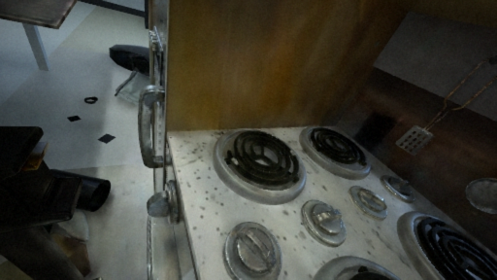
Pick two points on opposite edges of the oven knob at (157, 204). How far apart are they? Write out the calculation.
True size ≈ 3.1 cm
Edges: (146, 205), (172, 203)
Size in the image = √((172 - 146)² + (205 - 203)²) = 26 px
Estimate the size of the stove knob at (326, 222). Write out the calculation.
True size ≈ 3.3 cm
Edges: (326, 206), (326, 234)
Size in the image = 234 - 206 = 28 px
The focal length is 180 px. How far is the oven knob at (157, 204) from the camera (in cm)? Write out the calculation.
Depth = focal length × true size / size in the image = 180 × 3.1 / 26 = 21.5 cm
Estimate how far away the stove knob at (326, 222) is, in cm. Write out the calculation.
Depth = focal length × true size / size in the image = 180 × 3.3 / 28 = 21.2 cm
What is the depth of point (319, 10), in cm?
23.4
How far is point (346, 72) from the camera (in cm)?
33.4
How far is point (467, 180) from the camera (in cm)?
27.4
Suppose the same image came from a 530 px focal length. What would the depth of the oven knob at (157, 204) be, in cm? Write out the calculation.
Depth = focal length × true size / size in the image = 530 × 3.1 / 26 = 63.2 cm
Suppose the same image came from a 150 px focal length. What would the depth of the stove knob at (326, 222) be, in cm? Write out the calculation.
Depth = focal length × true size / size in the image = 150 × 3.3 / 28 = 17.7 cm
